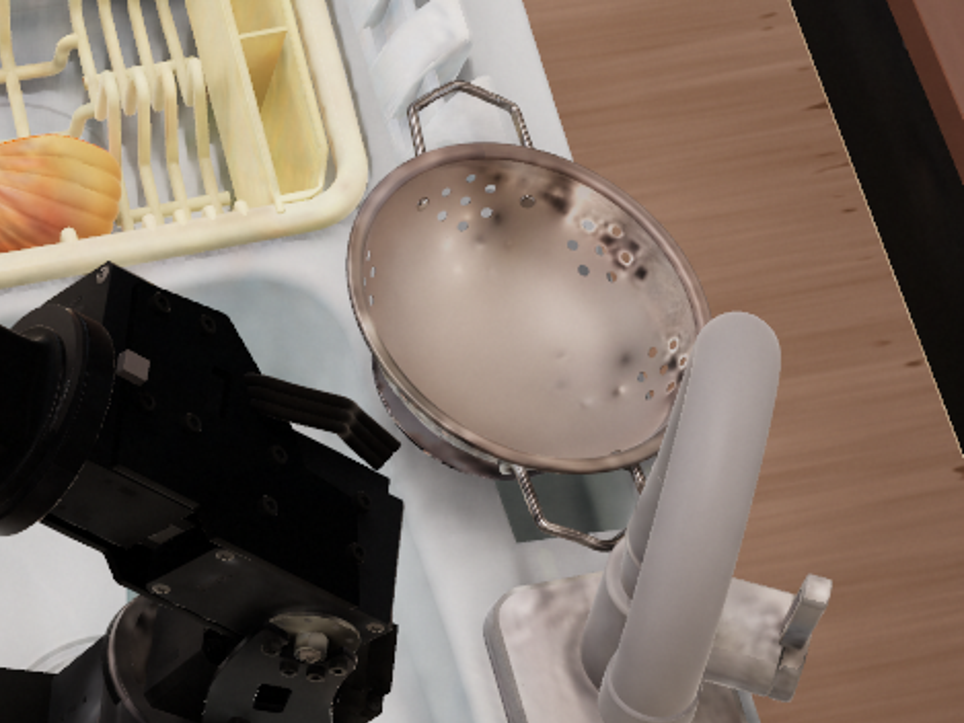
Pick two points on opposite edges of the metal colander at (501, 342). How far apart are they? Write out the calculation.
Real size ≈ 8.9 cm
Edges: (427, 453), (610, 182)
Apparent size = √((610 − 427)² + (453 − 182)²) = 327 px
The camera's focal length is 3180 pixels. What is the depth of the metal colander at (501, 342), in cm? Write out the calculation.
Distance from the camera = focal length × real size / apparent size = 3180 × 8.9 / 327 = 86.6 cm
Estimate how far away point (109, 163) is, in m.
0.885
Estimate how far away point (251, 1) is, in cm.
92.7
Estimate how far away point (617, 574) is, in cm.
76.7
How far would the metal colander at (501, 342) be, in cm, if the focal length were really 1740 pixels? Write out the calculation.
Distance from the camera = focal length × real size / apparent size = 1740 × 8.9 / 327 = 47.4 cm
